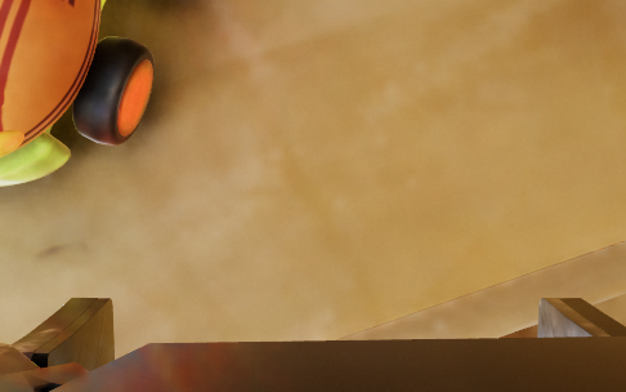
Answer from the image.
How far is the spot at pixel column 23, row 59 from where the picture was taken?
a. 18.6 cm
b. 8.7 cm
a. 18.6 cm
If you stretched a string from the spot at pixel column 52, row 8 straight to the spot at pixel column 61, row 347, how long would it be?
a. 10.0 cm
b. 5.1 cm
a. 10.0 cm
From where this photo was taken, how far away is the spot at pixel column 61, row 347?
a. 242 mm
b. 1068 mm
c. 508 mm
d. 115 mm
d. 115 mm
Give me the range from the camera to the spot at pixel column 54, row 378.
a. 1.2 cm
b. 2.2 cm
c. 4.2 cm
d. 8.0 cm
d. 8.0 cm
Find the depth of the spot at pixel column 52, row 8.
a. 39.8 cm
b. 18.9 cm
b. 18.9 cm
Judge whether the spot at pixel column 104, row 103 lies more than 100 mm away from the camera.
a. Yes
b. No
a. Yes
